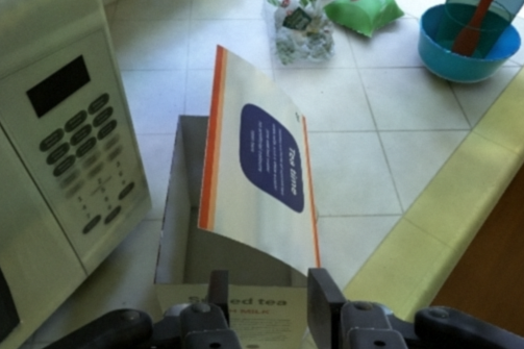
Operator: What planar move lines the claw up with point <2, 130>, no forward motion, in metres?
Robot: 0.129 meters to the left, then 0.062 meters up
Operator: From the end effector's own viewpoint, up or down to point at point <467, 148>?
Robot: Up
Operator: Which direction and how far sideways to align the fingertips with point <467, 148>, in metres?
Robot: 0.237 meters to the right
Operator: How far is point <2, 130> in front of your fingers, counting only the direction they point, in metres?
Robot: 0.058 meters
